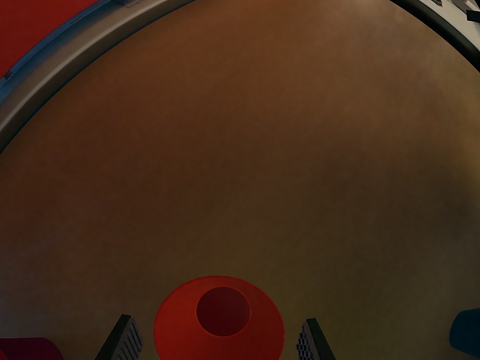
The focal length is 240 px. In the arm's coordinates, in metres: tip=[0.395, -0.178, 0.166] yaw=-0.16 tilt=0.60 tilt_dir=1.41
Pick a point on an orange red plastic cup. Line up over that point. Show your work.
Orange red plastic cup: pixel (219, 314)
Going straight down, the gripper lands at: (223, 299)
Gap right in the picture ~ -0.004 m
Gap up in the picture ~ -0.014 m
Picture right, in the arm's axes = (cos(yaw), sin(yaw)) = (cos(-0.16), sin(-0.16)) = (0.987, -0.159)
Picture up, in the arm's axes = (-sin(yaw), cos(yaw)) = (0.159, 0.987)
Move = gap right * picture right + gap up * picture up = -0.004 * (0.987, -0.159) + (-0.014) * (0.159, 0.987) = (-0.006, -0.013) m
New position = tip + move = (0.395, -0.178) + (-0.006, -0.013) = (0.389, -0.191) m
Length of the move = sqrt((-0.006)**2 + (-0.013)**2) = 0.014 m
Lined up before moving (within 0.02 m)? 0.014 < 0.02, so yes
